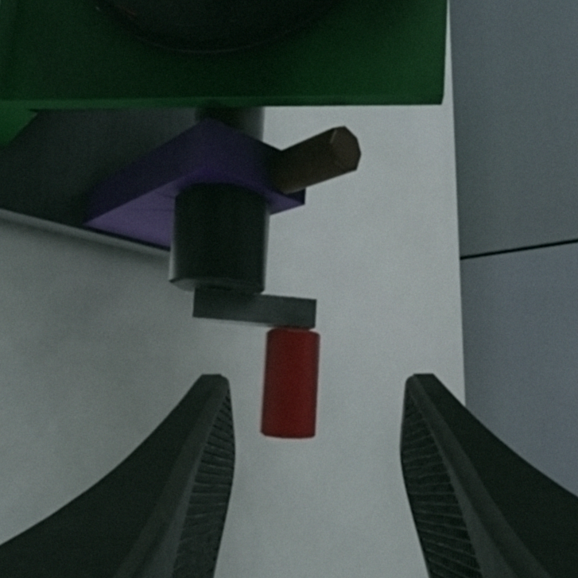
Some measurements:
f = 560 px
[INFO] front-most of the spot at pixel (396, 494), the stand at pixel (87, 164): stand at pixel (87, 164)
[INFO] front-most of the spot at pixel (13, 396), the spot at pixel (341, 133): spot at pixel (341, 133)
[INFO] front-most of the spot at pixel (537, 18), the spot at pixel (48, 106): spot at pixel (48, 106)
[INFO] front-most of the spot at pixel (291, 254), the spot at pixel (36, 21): spot at pixel (36, 21)
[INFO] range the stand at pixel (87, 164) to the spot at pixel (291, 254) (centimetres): 11.8
